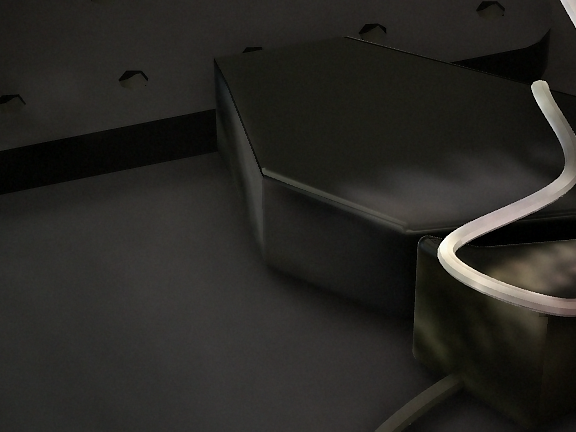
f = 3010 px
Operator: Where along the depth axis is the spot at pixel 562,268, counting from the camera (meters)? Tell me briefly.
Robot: Roughly 0.546 m.
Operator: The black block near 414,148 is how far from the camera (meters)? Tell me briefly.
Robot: 0.575 m, roughly.
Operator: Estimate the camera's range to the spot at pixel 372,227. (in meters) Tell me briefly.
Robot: Estimated at 0.565 m.
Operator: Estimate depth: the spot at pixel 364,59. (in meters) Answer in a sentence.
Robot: It's about 0.591 m away.
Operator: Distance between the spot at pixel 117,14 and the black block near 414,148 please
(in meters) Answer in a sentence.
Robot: It's about 0.081 m.
